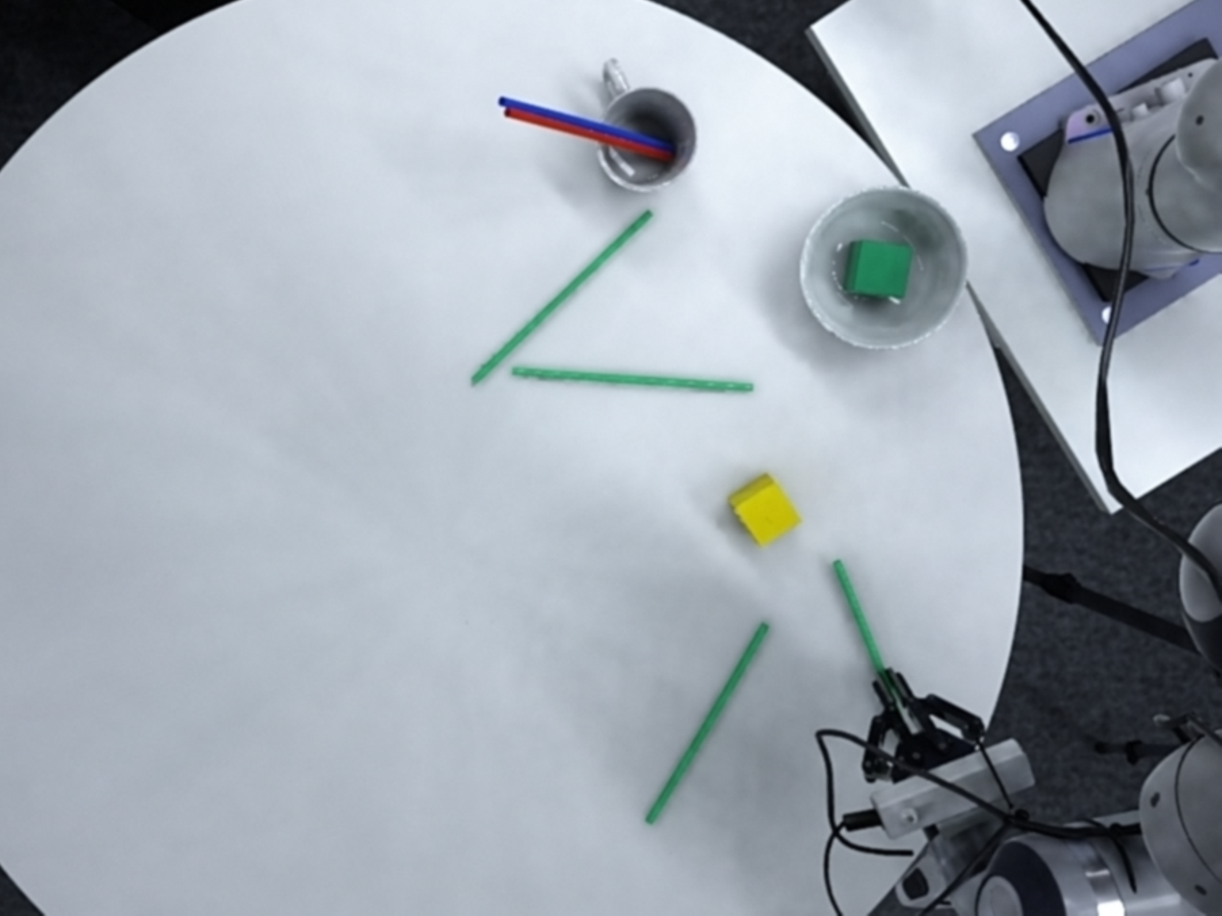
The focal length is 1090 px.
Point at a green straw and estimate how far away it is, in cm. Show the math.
Pixel: (619, 243)
Edge pixels: (474, 380), (651, 211)
Size in pixels = √((651 - 474)² + (380 - 211)²) = 245 px
Actual size ≈ 24.6 cm
Distance = focal length × actual size / size in pixels = 1090 × 24.6 / 245 = 109.4 cm
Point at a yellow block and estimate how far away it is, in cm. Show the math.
Pixel: (771, 514)
Edge pixels: (748, 483), (781, 535)
Size in pixels = √((781 - 748)² + (535 - 483)²) = 62 px
Actual size ≈ 6.4 cm
Distance = focal length × actual size / size in pixels = 1090 × 6.4 / 62 = 112.5 cm
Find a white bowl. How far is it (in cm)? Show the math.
Pixel: (909, 320)
Edge pixels: (801, 267), (968, 267)
Size in pixels = 968 - 801 = 167 px
Actual size ≈ 15.6 cm
Distance = focal length × actual size / size in pixels = 1090 × 15.6 / 167 = 101.8 cm
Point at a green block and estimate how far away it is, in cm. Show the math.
Pixel: (882, 260)
Edge pixels: (846, 264), (908, 273)
Size in pixels = √((908 - 846)² + (273 - 264)²) = 63 px
Actual size ≈ 6.1 cm
Distance = focal length × actual size / size in pixels = 1090 × 6.1 / 63 = 105.5 cm
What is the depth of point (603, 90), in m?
1.09
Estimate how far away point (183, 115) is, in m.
1.10
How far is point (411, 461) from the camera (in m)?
1.13
